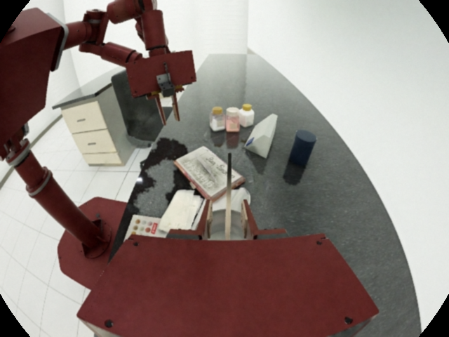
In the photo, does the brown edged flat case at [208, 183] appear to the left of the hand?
yes
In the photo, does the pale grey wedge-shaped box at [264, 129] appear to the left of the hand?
no
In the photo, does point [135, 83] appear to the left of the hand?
yes
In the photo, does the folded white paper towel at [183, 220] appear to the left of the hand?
yes
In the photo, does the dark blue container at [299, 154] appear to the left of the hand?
no
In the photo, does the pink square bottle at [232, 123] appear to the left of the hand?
no
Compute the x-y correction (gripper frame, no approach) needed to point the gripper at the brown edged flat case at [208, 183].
left by 1.4 inches, then down by 1.3 inches
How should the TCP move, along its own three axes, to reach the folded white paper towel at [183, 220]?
left by 2.9 inches, then down by 2.9 inches, then forward by 3.5 inches
